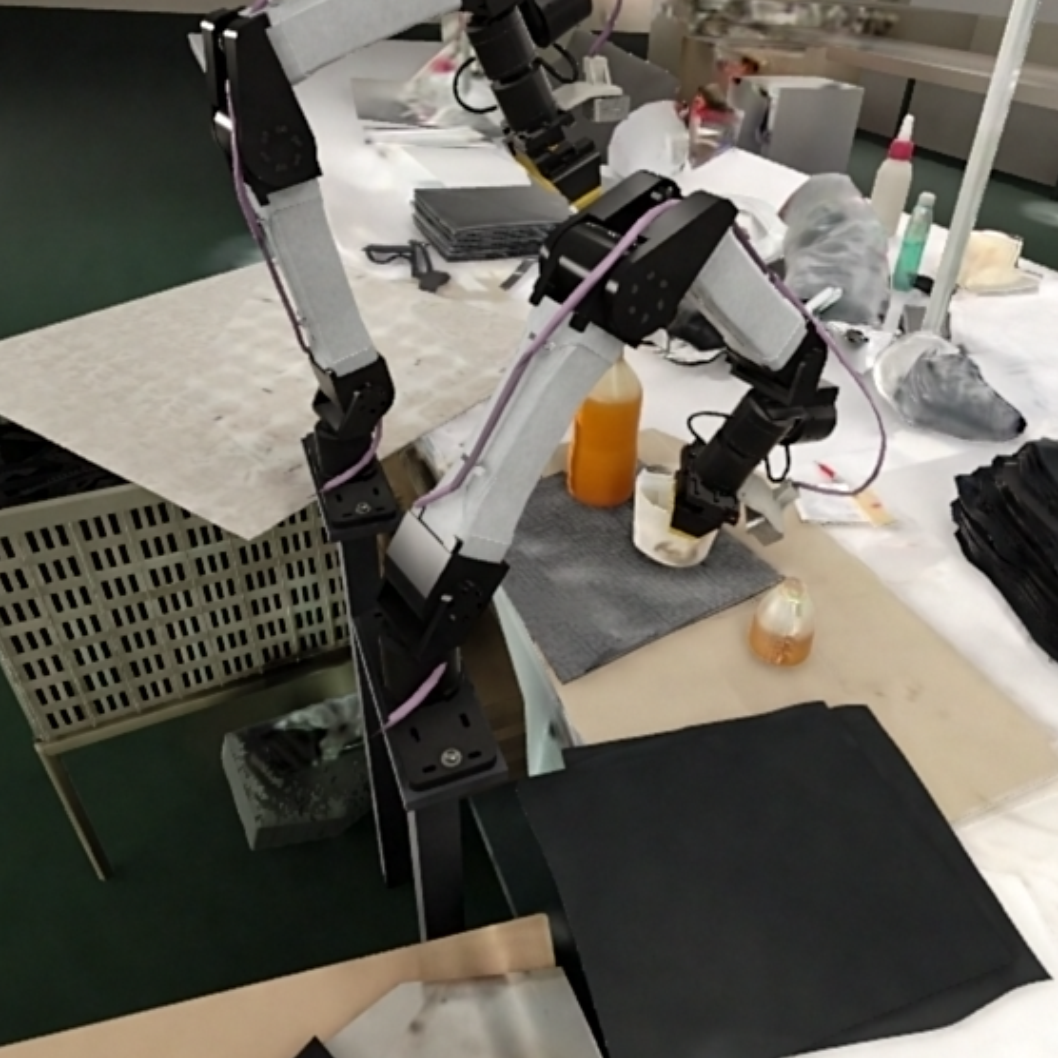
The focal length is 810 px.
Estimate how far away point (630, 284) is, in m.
0.55
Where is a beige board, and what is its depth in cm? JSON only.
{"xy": [952, 708], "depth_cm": 82.2}
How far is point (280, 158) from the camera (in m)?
0.69
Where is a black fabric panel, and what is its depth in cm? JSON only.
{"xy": [783, 910], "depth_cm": 63.0}
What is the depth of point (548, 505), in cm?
105.8
